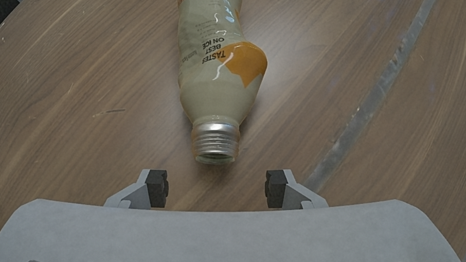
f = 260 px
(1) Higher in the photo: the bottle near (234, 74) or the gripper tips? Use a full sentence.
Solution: In the photo, the bottle near (234, 74) appears higher than the gripper tips.
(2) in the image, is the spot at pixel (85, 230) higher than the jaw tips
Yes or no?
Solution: No.
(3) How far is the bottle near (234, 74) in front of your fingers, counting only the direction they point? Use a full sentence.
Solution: Looking down the gripper's axis, the fingertips are behind the bottle near (234, 74) by 5.6 cm.
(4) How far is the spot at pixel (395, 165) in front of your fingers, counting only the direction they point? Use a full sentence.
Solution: Looking down the gripper's axis, the fingertips are behind the spot at pixel (395, 165) by 7.0 cm.
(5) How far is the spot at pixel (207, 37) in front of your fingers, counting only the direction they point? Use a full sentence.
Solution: Looking down the gripper's axis, the fingertips are behind the spot at pixel (207, 37) by 8.1 cm.
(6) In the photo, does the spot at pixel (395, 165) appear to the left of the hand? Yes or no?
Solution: No
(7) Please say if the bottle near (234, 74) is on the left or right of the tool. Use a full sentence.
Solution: Relative to my fingers, the bottle near (234, 74) is on my right.
